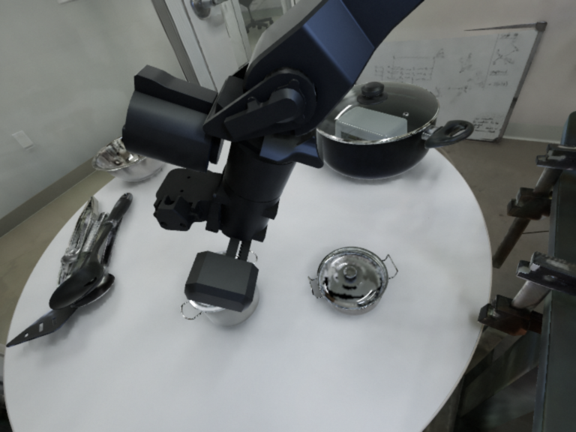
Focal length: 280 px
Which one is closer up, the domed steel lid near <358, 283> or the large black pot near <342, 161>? domed steel lid
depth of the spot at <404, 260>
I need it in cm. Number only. 44.5
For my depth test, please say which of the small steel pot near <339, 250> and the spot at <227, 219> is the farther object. small steel pot near <339, 250>
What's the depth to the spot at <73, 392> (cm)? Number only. 40.3
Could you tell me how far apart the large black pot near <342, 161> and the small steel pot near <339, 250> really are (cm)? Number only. 20.6
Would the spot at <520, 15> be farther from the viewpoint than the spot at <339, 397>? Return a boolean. True
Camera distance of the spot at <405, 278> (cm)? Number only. 42.4
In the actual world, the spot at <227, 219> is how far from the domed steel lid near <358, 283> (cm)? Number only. 21.0
